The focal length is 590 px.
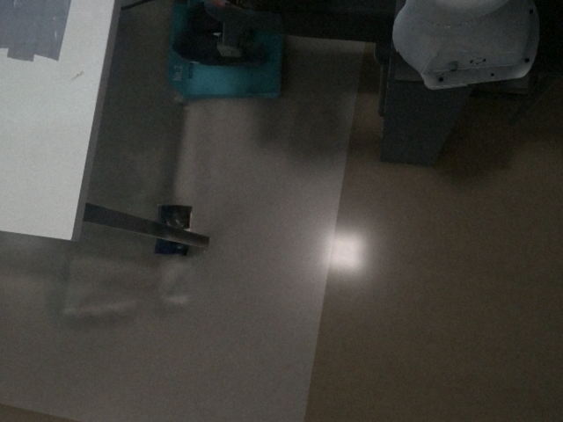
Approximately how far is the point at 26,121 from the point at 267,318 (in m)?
0.858

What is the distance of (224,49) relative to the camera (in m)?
1.576

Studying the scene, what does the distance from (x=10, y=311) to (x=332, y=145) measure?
3.374ft

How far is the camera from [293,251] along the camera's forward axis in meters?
1.601

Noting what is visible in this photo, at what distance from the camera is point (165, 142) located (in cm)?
169.4

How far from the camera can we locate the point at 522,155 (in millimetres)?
1553

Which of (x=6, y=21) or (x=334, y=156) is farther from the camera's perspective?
(x=334, y=156)

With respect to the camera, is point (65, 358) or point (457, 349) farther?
point (65, 358)

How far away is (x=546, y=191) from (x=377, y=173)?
435mm

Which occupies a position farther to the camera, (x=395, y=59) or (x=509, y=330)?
(x=509, y=330)

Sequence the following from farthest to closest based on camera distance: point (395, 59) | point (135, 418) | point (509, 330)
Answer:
1. point (135, 418)
2. point (509, 330)
3. point (395, 59)

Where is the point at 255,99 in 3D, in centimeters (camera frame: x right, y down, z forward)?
(-7.4, -31.5, 167.5)

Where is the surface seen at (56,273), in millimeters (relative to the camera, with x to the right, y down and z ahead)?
(-640, 179, 1685)

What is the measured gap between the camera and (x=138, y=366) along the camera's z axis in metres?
1.615

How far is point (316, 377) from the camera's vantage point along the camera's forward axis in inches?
60.89

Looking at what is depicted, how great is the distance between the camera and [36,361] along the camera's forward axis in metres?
1.657

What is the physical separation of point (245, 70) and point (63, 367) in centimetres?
96.8

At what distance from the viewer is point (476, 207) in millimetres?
1551

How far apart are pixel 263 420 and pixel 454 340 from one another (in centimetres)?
53.7

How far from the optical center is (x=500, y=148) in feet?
5.131

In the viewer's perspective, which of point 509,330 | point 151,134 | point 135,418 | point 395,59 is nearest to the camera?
point 395,59

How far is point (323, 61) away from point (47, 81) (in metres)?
0.895

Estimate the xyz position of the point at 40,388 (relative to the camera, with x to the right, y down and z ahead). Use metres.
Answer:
(-0.669, 0.493, 1.644)
